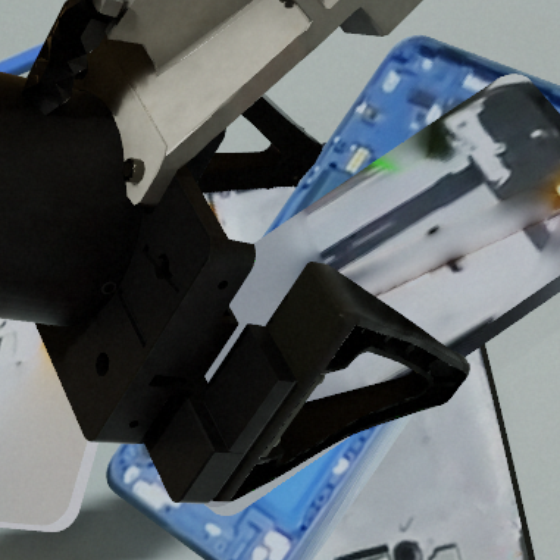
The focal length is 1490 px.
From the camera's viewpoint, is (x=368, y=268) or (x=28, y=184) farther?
(x=368, y=268)

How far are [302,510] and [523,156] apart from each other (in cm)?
11.9

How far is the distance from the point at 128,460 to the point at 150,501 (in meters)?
0.02

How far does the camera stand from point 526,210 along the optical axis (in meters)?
0.42

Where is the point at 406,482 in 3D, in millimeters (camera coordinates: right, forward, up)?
(35, 410, -56)

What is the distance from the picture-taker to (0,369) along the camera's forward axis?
50.3 centimetres

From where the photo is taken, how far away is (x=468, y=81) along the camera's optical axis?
0.46 m

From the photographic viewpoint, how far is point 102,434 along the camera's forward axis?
1.138 feet

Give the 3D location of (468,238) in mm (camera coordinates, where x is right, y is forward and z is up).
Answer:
(53, 422, 12)

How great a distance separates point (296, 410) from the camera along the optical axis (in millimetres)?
342

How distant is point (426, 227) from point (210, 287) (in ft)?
0.39

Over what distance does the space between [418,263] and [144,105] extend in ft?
0.38

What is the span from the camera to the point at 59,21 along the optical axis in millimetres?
331

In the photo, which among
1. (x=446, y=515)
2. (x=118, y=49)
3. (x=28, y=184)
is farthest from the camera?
(x=446, y=515)

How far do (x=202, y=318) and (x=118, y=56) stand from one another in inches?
2.63

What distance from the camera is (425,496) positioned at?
0.41 meters

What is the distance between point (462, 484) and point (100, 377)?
0.11 metres

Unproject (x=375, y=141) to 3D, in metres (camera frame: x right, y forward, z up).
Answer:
(0.030, 0.465, 0.043)

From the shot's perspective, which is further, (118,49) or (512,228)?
(512,228)

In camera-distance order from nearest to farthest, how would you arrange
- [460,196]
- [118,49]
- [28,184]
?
[28,184] → [118,49] → [460,196]

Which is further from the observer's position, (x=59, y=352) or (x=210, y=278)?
(x=59, y=352)

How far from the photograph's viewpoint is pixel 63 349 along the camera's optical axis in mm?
364

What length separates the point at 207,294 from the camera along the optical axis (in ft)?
1.08
